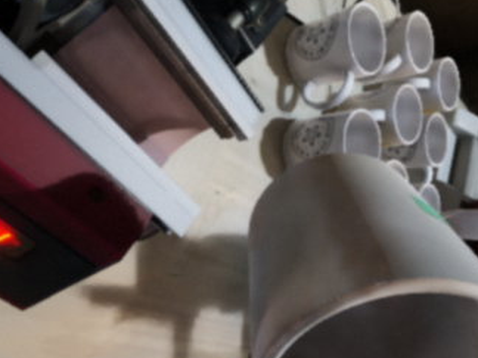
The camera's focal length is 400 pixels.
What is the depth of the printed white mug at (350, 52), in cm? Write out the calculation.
True size ≈ 12.3 cm
Edge pixels: (293, 76), (384, 38)
Size in pixels = √((384 - 293)² + (76 - 38)²) = 99 px
Distance = focal length · true size / size in pixels = 400 · 12.3 / 99 = 49.7 cm
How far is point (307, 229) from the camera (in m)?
0.130
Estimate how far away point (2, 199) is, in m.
0.201
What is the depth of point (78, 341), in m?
0.365
